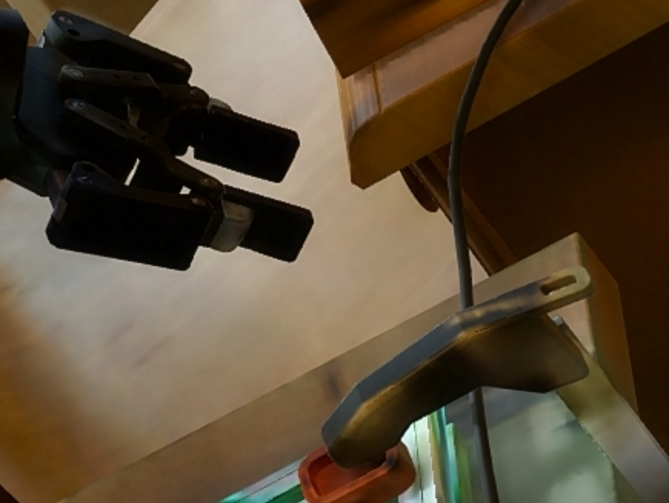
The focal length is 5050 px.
which nearer pixel <208, 225> vs pixel <368, 269> = Pixel <208, 225>
pixel <196, 279> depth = 2.49 m
pixel <16, 474> z distance from camera = 2.40 m
depth to pixel <168, 83> = 1.96 m
pixel <48, 208> z-depth = 2.60 m
real distance pixel <16, 474> to pixel <208, 225> = 0.52 m
